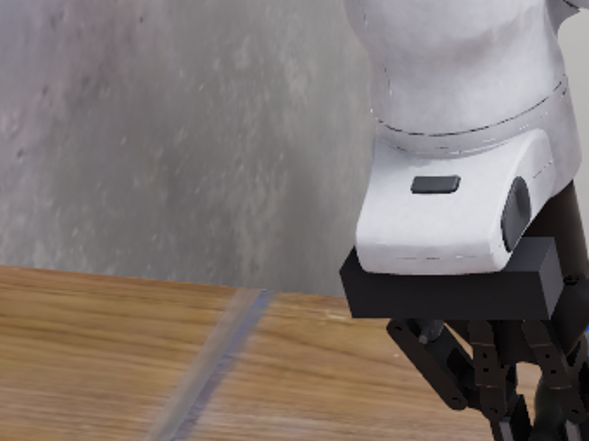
Range to the surface at <323, 369>?
[A] 11 centimeters
[B] 23 centimeters
[C] 51 centimeters
[D] 110 centimeters
Answer: D
What's the z-distance of the surface at <286, 26> from the camera?
[A] 261 centimeters
[B] 111 centimeters
[C] 170 centimeters
[D] 73 centimeters
Answer: C
Is the surface at <330, 180> nearer than 300 centimeters to the camera or not?
[A] Yes
[B] No
Answer: A
Where along the depth axis is the surface at <582, 388>, counting from the camera?
[A] 178 centimeters
[B] 86 centimeters
[C] 42 centimeters
[D] 20 centimeters
Answer: B
How far does the surface at <312, 223> lie from the point of view of this shot?
[A] 179 centimeters
[B] 110 centimeters
Answer: A
Checking: how far is the surface at <402, 407> from my camera right now?
[A] 231 centimeters
[B] 503 centimeters
[C] 106 centimeters
Answer: C
What's the camera depth reading for the surface at <170, 229>?
[A] 153 centimeters
[B] 39 centimeters
[C] 77 centimeters
Answer: A
